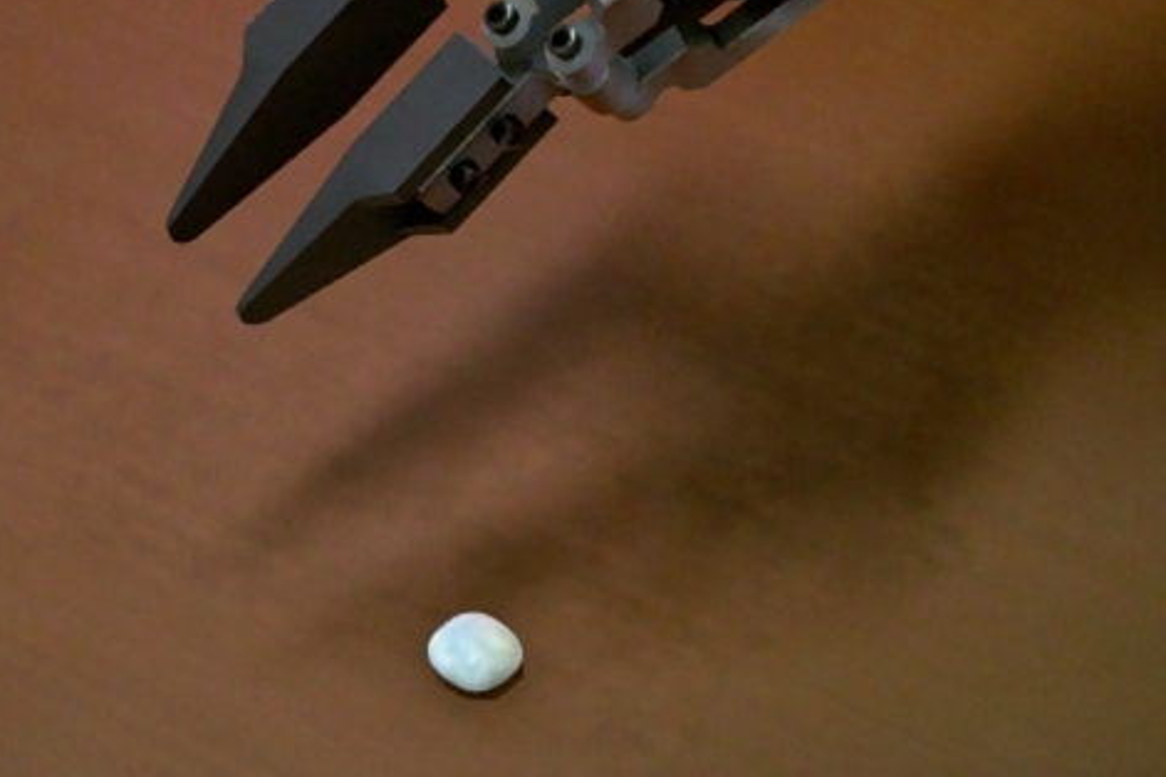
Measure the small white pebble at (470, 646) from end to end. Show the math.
True size ~ 1.4 cm
Edges: (447, 623), (503, 680)
Apparent size = sqrt((503 - 447)**2 + (680 - 623)**2) = 80 px
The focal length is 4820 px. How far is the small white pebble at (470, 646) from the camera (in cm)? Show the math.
Distance = focal length * true size / apparent size = 4820 * 1.4 / 80 = 84.3 cm
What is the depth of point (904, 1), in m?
0.965
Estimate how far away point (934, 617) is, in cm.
84.5
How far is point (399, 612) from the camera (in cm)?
84.5
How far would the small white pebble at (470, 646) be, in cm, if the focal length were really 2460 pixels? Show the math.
Distance = focal length * true size / apparent size = 2460 * 1.4 / 80 = 43.0 cm
